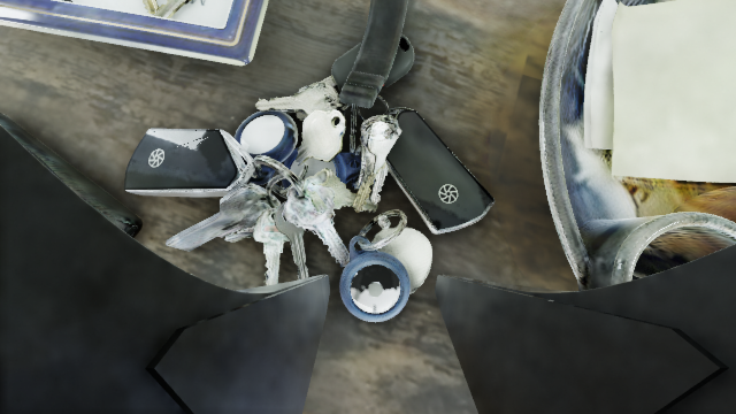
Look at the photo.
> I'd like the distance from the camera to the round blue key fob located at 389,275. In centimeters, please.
11.9 centimeters
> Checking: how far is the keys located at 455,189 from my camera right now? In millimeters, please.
125 millimeters
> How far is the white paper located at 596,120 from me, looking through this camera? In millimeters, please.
126 millimeters
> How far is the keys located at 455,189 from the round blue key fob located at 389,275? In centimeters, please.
5.8 centimeters
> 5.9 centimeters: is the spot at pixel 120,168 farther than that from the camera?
yes
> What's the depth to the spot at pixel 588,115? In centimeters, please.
12.7 centimeters
